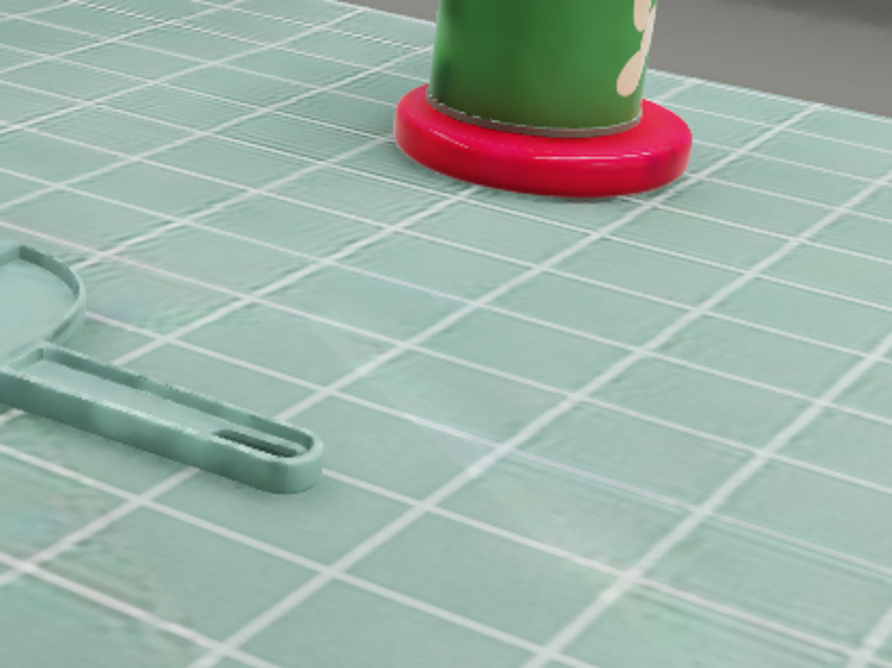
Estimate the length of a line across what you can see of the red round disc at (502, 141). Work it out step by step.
Real size ≈ 9.4 cm
Edges: (393, 134), (689, 154)
Apparent size = √((689 − 393)² + (154 − 134)²) = 297 px
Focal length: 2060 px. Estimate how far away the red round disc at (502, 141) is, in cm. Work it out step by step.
Distance = focal length × real size / apparent size = 2060 × 9.4 / 297 = 65.2 cm
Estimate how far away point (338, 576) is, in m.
0.41
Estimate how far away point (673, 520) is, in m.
0.44
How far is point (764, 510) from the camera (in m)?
0.45
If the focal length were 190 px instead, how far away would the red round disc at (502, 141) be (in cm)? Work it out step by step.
Distance = focal length × real size / apparent size = 190 × 9.4 / 297 = 6.0 cm
